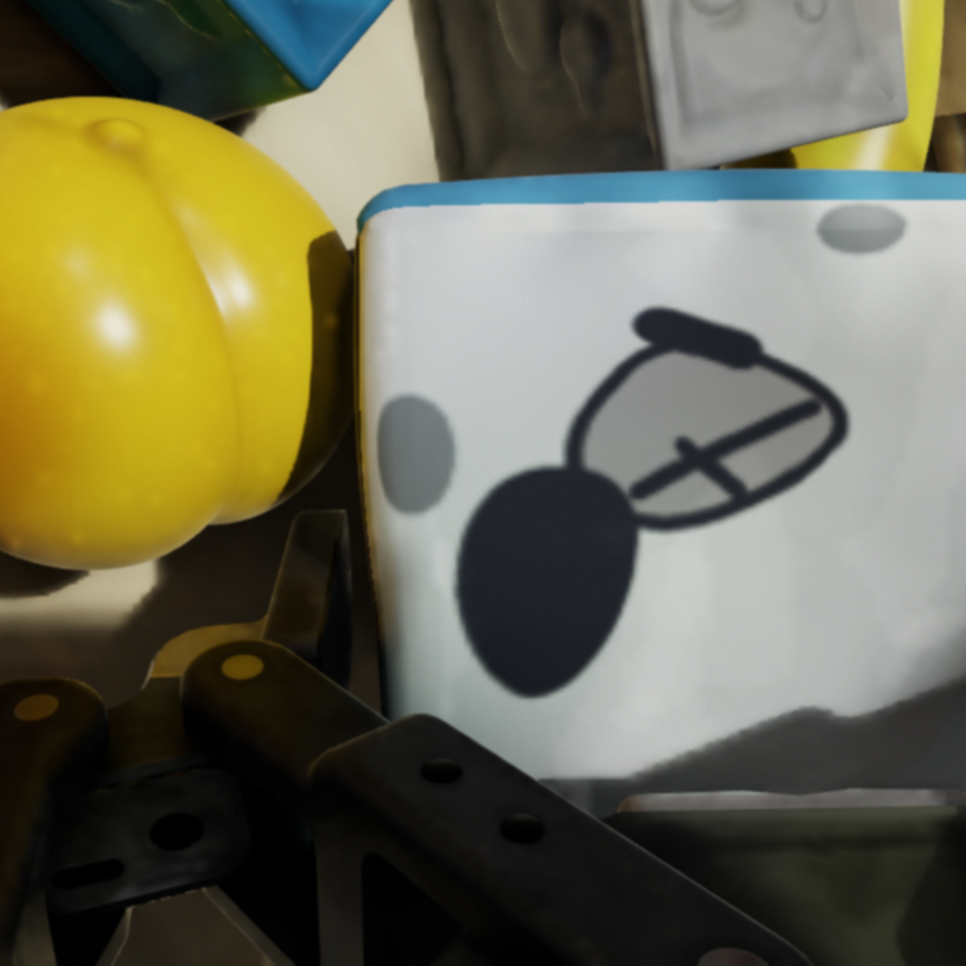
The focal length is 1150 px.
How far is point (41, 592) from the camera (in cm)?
17.4
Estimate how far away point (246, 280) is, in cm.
12.8
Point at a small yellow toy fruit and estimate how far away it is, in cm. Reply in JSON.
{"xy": [92, 322], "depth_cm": 11.8}
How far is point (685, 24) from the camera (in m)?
0.164
